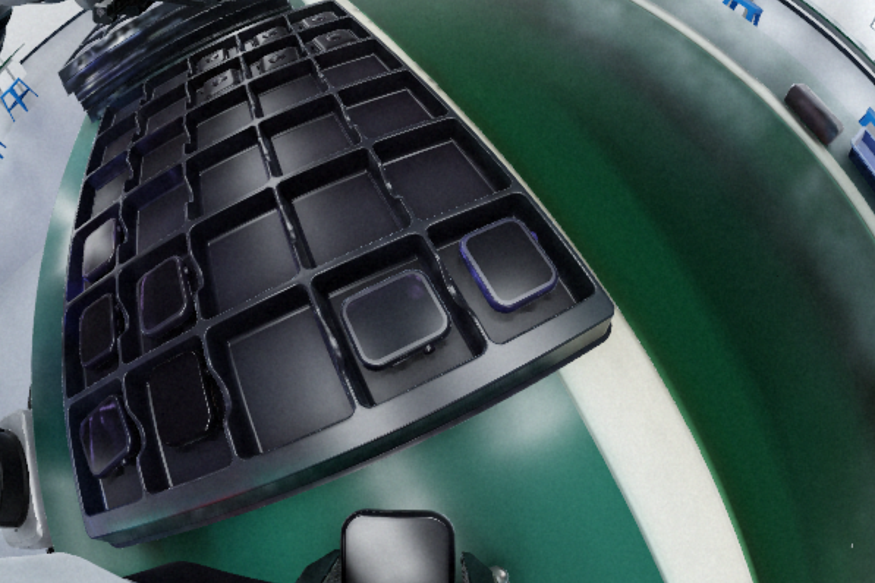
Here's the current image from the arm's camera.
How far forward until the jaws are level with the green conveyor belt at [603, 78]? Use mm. 206
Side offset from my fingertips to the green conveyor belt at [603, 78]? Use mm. right by 173
